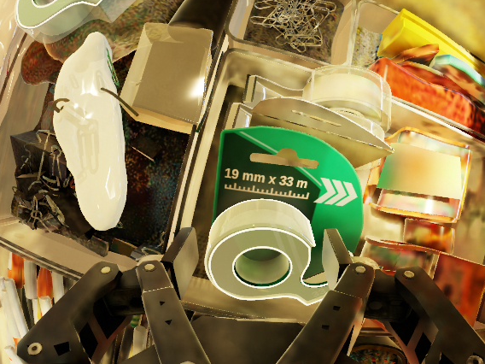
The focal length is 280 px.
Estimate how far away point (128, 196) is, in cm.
17.8
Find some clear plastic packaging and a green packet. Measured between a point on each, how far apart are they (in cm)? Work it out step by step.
Clear plastic packaging: pixel (429, 161), depth ≈ 15.3 cm
Green packet: pixel (267, 197), depth ≈ 15.3 cm
Difference across the image ≈ 10.1 cm
Depth difference = 15.3 − 15.3 = 0.0 cm
Straight-line distance = √(difference across the image² + depth difference²) = √(10.1² + 0.0²) = 10.1 cm
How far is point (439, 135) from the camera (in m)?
0.190
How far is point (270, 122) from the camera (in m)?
0.133
